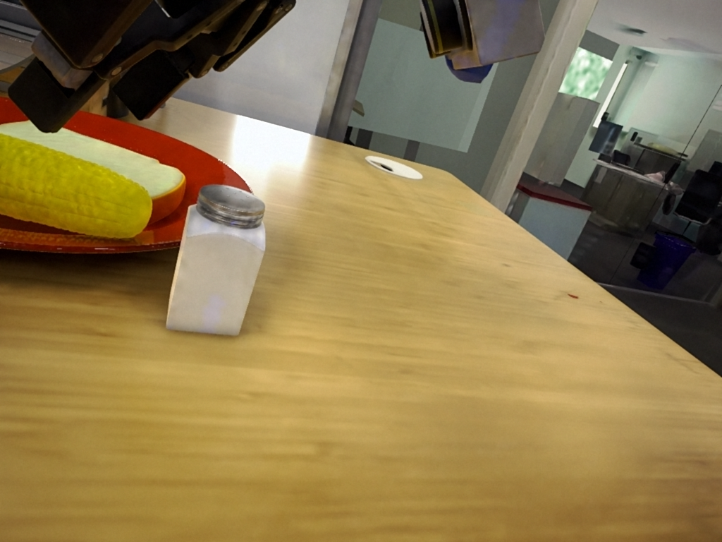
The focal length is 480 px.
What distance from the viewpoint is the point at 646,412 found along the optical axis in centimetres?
30.3

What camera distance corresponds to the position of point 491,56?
0.151 m

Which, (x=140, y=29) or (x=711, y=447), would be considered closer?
(x=140, y=29)

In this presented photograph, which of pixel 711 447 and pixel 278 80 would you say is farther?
pixel 278 80

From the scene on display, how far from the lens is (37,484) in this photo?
14.6cm

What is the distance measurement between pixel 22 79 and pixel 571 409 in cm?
31.1

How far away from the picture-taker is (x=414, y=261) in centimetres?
41.2

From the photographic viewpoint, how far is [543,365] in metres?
0.316

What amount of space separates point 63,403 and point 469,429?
17.4 cm

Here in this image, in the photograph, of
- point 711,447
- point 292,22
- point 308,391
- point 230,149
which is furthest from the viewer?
point 292,22

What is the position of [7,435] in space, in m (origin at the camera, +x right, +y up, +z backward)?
(-0.115, -0.053, -0.157)

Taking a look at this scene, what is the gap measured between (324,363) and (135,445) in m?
0.098

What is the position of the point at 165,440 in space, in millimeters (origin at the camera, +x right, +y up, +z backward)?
(-71, -61, -174)

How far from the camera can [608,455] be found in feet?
0.817

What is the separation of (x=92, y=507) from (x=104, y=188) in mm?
155

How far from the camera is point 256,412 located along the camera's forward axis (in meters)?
0.200

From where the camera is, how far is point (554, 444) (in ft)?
0.799
